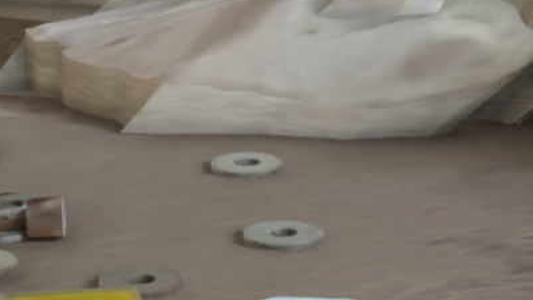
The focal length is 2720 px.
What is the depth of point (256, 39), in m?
1.05
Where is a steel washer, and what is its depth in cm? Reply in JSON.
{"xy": [267, 239], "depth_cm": 90.7}
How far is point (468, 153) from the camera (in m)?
1.01
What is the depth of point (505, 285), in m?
0.86
